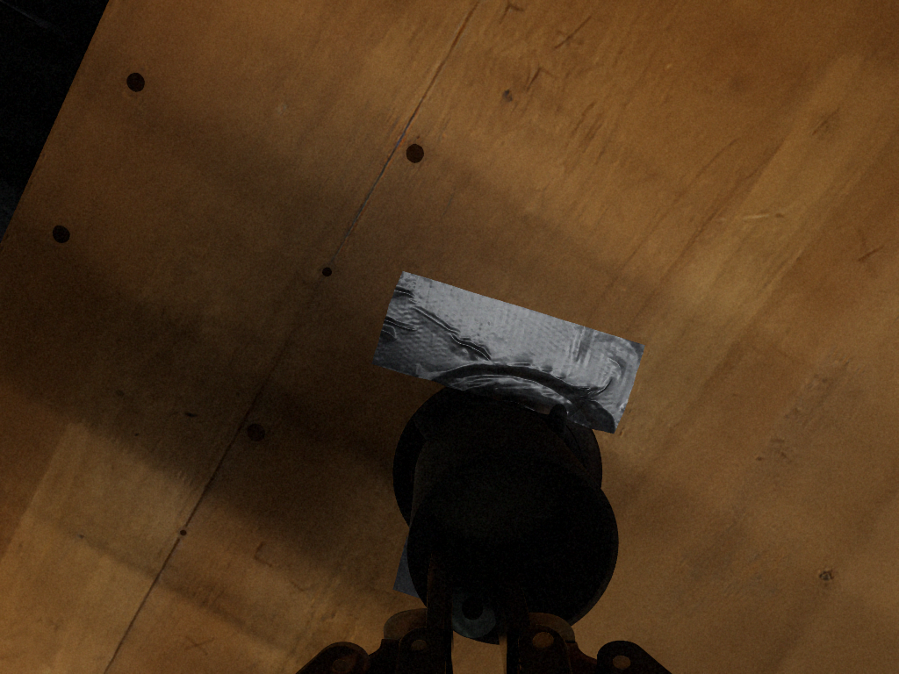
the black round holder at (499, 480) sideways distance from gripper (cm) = 1.7 to the right
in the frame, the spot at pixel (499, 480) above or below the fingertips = above
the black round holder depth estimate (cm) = 24.2
